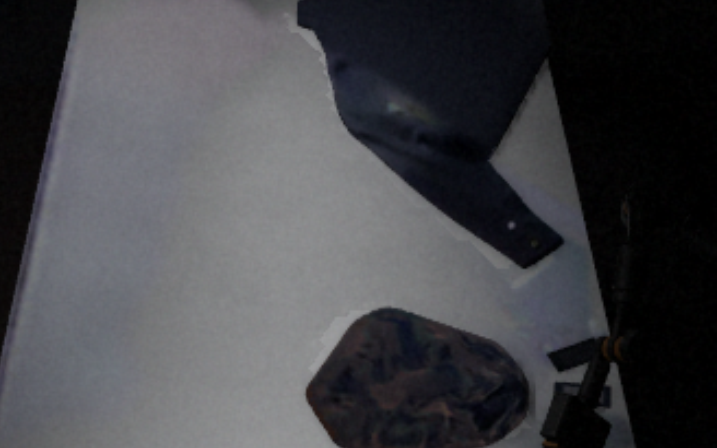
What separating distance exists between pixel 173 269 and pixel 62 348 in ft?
1.07

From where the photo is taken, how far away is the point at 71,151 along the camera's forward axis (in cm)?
312.8

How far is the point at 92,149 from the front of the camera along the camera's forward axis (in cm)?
313.0

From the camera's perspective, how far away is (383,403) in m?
2.41

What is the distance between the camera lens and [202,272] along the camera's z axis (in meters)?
2.78

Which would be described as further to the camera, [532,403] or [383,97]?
[383,97]

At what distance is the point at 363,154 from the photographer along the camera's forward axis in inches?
120.44

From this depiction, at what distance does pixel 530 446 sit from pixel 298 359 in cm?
54.8

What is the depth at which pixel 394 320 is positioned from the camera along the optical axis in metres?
2.58

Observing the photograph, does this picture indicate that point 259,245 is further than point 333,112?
No

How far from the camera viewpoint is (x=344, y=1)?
139.29 inches

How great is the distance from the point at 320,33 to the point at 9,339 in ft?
4.37

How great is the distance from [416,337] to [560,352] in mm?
319

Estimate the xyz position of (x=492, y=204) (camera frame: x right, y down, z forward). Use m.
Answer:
(0.332, -0.049, 2.858)

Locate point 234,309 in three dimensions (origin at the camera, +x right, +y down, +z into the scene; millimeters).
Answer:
(-286, 198, 2686)

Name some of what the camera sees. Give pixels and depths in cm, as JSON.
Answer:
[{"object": "dark folded garment", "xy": [440, 42], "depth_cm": 335.7}, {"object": "black tag card", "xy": [558, 357], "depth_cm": 253.0}]

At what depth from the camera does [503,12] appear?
345.3 cm
